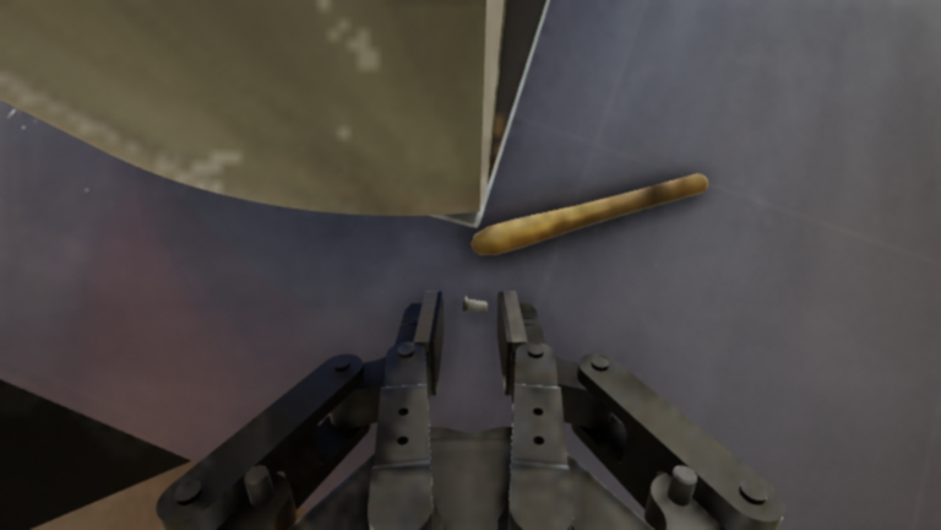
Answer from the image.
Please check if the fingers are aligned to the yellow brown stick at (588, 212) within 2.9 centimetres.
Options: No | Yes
No
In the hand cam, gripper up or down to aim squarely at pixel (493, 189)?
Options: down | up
up
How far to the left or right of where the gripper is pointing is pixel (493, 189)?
Right by 1.1 centimetres.
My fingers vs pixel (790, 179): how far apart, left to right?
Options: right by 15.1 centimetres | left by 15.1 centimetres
right by 15.1 centimetres
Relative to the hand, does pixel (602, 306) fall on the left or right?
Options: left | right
right
